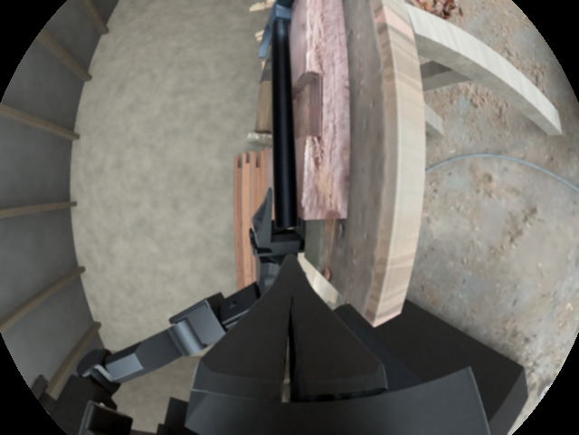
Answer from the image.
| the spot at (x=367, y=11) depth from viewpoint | 12.9cm |
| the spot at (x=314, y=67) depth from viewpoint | 16.9cm |
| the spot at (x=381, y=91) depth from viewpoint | 14.2cm |
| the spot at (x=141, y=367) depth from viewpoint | 35.3cm |
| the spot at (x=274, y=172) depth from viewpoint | 20.2cm |
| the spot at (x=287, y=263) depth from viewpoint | 9.6cm |
